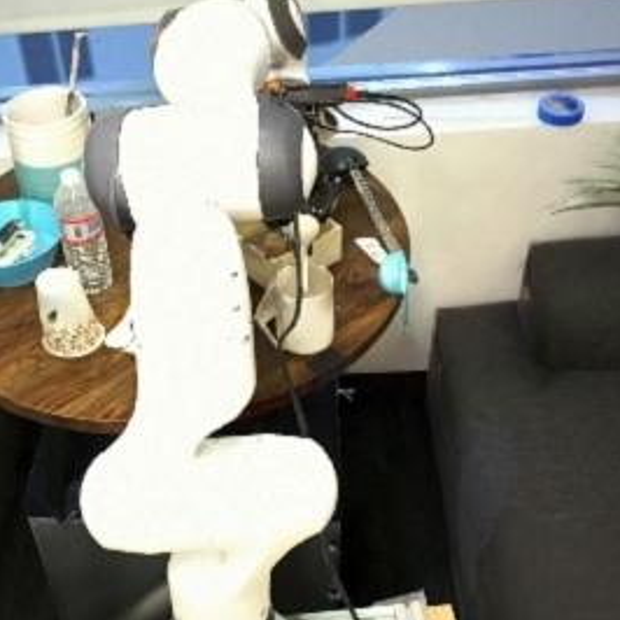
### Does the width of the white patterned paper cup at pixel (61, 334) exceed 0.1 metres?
Nope.

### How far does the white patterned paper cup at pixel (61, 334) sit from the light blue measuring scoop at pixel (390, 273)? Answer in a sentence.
The distance from the light blue measuring scoop at pixel (390, 273) to the white patterned paper cup at pixel (61, 334) is 0.47 metres.

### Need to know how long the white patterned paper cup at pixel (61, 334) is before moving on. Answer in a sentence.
The overall length of the white patterned paper cup at pixel (61, 334) works out to 0.13 metres.

